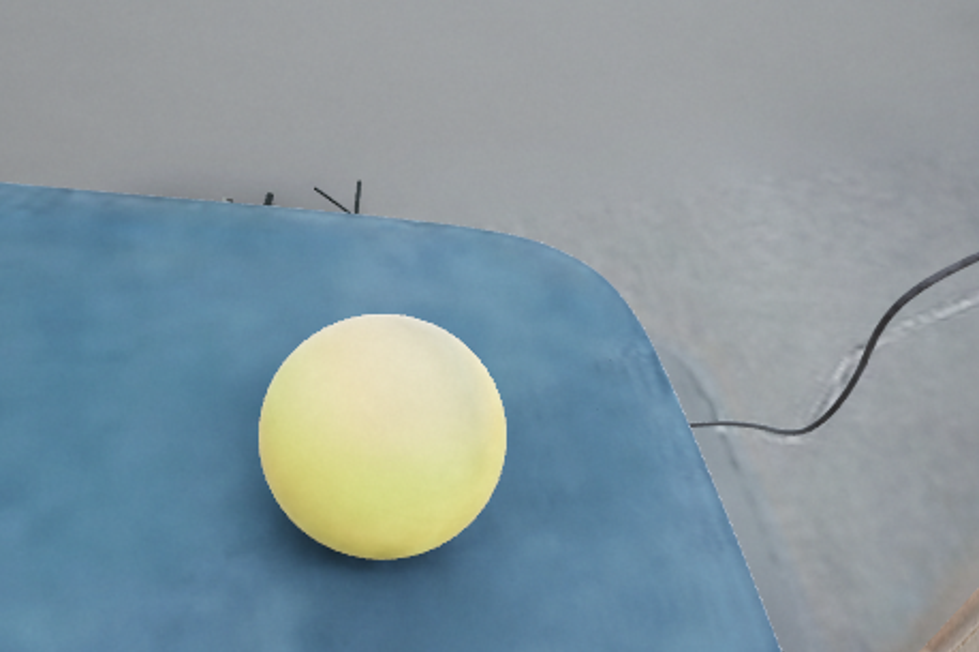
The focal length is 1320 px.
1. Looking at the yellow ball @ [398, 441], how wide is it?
6.1 cm.
